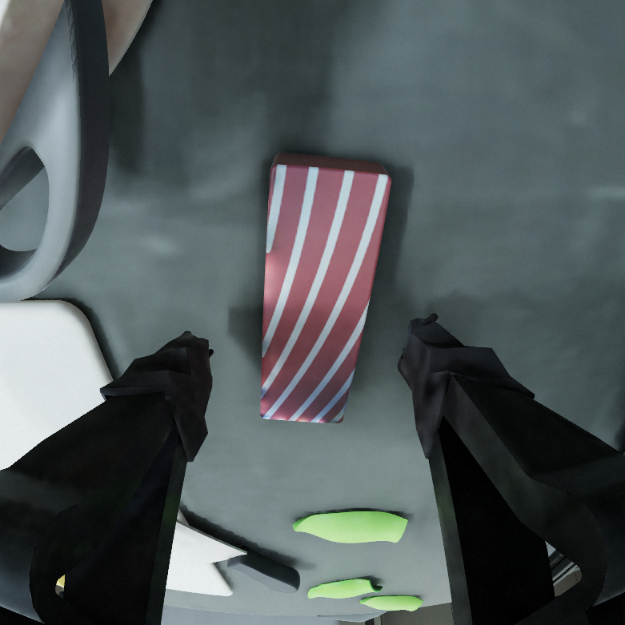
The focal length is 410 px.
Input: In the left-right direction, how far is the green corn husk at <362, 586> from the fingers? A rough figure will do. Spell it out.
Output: Four centimetres right.
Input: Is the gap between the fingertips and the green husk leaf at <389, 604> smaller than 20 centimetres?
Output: Nope.
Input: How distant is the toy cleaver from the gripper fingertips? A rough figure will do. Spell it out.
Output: Seventeen centimetres.
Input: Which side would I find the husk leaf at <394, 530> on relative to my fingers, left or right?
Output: Right.
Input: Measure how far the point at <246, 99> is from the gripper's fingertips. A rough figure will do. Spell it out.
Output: Six centimetres.
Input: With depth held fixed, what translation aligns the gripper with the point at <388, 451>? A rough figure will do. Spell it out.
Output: Three centimetres right, six centimetres down.
